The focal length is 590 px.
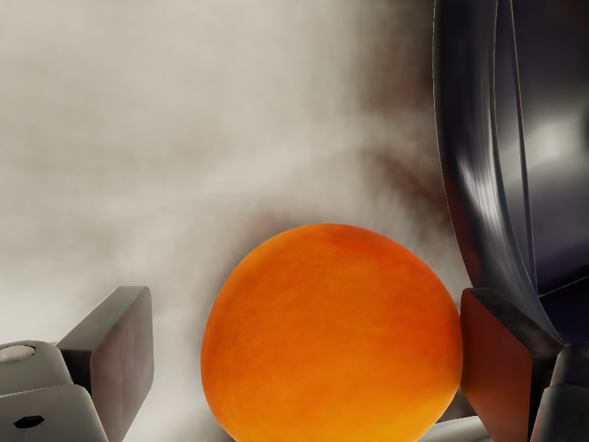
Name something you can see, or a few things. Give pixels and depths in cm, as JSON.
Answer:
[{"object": "orange fruit", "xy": [331, 320], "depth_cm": 11.0}]

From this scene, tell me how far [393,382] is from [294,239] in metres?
0.034

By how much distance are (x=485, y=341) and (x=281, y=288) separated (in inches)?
1.52

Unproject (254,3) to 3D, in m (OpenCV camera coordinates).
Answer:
(-0.009, -0.049, 0.135)

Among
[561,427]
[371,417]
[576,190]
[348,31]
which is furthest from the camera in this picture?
[576,190]

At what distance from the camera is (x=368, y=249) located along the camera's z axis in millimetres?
120

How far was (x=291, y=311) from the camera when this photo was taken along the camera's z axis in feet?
0.364

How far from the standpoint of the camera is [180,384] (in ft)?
0.483

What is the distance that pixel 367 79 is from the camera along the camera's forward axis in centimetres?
14.9

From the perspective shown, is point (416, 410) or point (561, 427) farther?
point (416, 410)

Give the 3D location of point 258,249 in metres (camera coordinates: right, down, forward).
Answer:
(-0.008, 0.006, 0.128)

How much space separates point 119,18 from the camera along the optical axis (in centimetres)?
12.5

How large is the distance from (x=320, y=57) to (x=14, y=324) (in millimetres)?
93

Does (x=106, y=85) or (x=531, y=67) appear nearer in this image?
(x=106, y=85)

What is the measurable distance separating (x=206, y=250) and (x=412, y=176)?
0.059m

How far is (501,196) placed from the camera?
0.428 feet

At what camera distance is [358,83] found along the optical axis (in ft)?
0.485

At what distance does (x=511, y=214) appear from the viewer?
0.462 feet
